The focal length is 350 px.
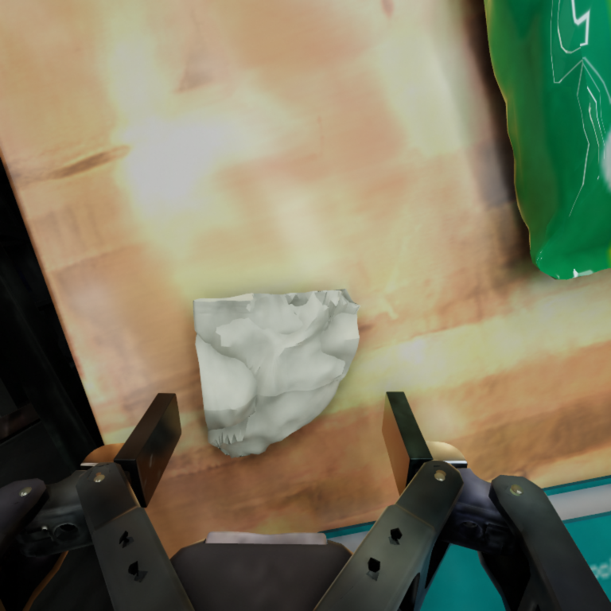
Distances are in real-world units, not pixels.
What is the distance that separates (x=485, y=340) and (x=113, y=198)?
185 mm

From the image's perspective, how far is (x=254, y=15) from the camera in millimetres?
153

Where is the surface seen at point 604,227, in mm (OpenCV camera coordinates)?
(115, -30, 136)

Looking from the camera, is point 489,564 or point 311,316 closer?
point 489,564

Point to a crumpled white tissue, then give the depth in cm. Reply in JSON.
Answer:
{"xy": [277, 358], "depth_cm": 14.7}

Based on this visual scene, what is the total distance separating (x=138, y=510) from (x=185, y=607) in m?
0.027

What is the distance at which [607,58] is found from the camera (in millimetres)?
119

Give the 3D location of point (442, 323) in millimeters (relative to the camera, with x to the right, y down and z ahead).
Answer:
(65, 8, 168)

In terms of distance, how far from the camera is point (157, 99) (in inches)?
6.16

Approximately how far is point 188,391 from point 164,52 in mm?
152

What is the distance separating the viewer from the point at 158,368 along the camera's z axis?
17.0cm

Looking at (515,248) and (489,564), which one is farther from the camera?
(515,248)

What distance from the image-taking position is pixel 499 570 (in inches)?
3.92

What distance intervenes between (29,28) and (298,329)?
17.5cm

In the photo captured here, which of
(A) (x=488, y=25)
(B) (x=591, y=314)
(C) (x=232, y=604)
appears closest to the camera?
(C) (x=232, y=604)

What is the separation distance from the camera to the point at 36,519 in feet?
0.313

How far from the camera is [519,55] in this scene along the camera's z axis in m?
0.132

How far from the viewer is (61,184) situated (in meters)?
0.160
